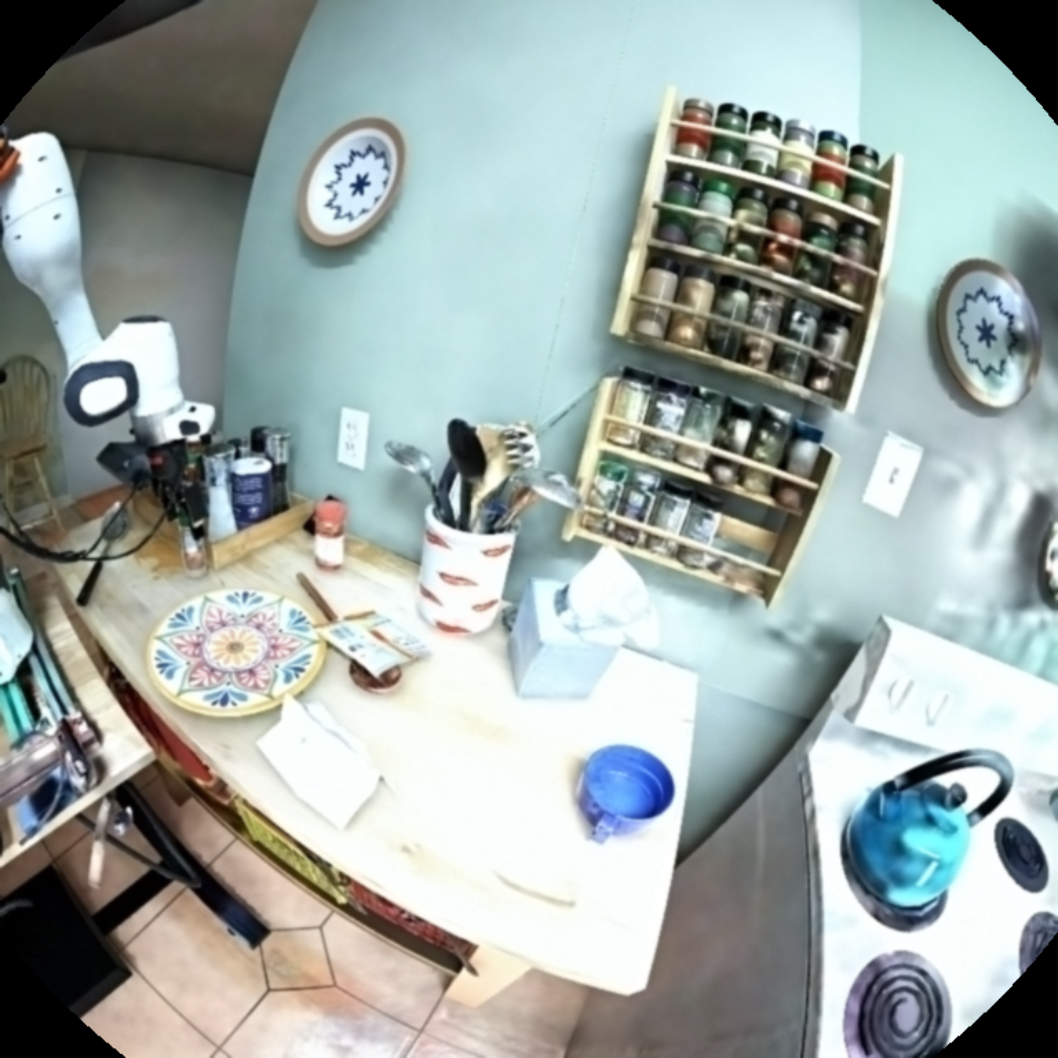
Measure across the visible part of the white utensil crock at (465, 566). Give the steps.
Physical size: about 12.9 cm
Endpoints: (421, 561), (506, 571)
Size in the image = sqrt((506 - 421)^2 + (571 - 561)^2) = 86 px
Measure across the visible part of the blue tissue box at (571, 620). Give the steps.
Physical size: about 15.1 cm
Endpoints: (554, 580), (598, 681)
Size in the image = sqrt((598 - 554)^2 + (681 - 580)^2) = 110 px
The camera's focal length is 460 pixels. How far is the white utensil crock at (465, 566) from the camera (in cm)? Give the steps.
Depth = focal length * physical size / size in the image = 460 * 12.9 / 86 = 69.0 cm
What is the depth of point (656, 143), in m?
0.41
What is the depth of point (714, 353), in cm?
51.2
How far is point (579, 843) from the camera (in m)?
0.41
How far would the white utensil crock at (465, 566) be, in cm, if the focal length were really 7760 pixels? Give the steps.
Depth = focal length * physical size / size in the image = 7760 * 12.9 / 86 = 1164.0 cm
